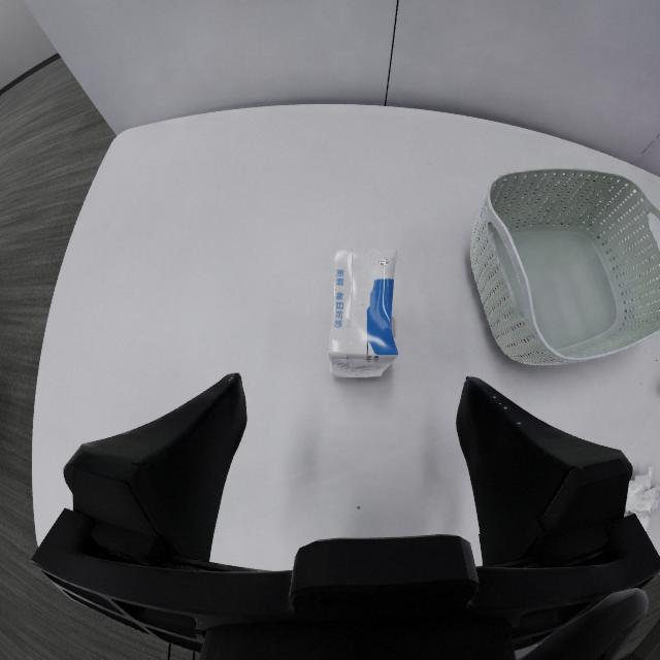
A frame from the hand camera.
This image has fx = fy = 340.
Could you work out the distance between point (377, 368) and the green basket located at (556, 304)? (in centimeters)
~21.1 centimeters
Not the pixel distance, the real one: how far is point (151, 595) from point (627, 377)? (in centimeters)
~40.8 centimeters
quick q: the green basket located at (556, 304) farther from cam than point (357, 339)? Yes or no?
yes
How far away from the viewer does point (520, 30) sit? (in centimeters)
~20.8 centimeters
From the viewpoint of this shot, is point (355, 383) under 48 centimeters away? Yes or no?
yes
How far is point (377, 368) from me, looking through this camera? (in centimeters)
~19.9 centimeters
